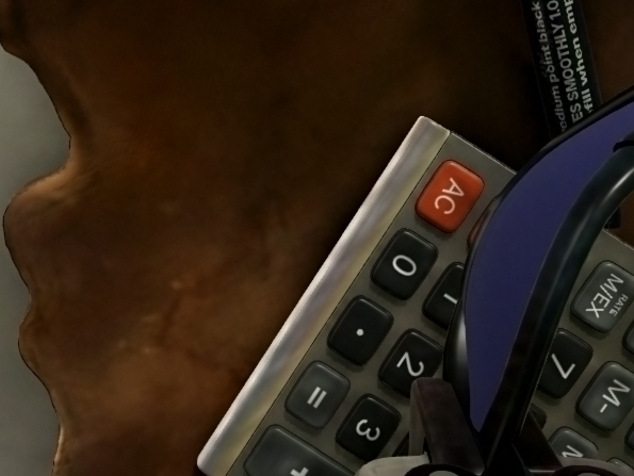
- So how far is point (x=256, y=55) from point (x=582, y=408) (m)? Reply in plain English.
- Close to 0.107 m.
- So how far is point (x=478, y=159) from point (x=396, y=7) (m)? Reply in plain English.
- Close to 0.038 m.
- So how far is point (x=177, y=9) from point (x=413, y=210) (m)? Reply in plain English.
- Close to 0.068 m.
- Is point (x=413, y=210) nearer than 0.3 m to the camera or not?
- Yep
